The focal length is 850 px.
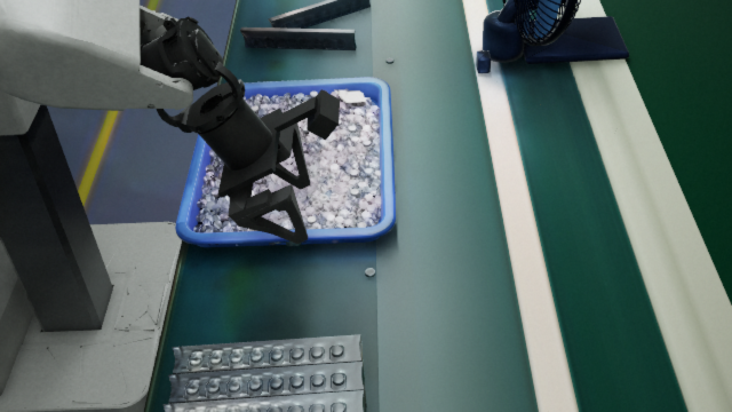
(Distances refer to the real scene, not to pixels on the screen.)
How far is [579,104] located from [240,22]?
1.977ft

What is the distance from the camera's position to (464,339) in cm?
93.1

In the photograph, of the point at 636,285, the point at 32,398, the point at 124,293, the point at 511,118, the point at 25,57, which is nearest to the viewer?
the point at 25,57

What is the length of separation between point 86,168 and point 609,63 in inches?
65.44

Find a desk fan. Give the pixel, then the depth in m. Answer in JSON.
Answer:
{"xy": [503, 46], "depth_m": 1.314}

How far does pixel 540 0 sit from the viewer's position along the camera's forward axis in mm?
1268

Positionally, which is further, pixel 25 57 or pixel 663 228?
pixel 663 228

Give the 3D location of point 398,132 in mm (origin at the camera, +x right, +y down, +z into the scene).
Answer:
(47, -106, 1217)

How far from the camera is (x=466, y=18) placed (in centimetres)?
144.3

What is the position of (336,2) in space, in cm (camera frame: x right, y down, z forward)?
(-5.0, -34.6, 145.0)

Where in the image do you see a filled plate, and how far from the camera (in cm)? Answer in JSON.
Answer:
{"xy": [222, 383], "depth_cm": 81.5}

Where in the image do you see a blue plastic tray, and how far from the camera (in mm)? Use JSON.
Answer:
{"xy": [323, 236], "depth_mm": 1019}

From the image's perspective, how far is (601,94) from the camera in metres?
1.255

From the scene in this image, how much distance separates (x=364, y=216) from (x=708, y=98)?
555mm

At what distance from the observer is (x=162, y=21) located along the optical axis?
81.0cm

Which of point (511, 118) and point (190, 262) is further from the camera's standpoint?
point (511, 118)

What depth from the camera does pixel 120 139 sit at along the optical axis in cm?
257.3

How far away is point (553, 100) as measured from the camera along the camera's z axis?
4.120ft

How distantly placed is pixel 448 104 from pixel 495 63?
0.131 m

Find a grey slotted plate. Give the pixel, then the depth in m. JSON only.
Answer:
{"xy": [293, 37], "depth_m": 1.384}

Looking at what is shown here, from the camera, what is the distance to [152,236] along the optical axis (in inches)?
74.22
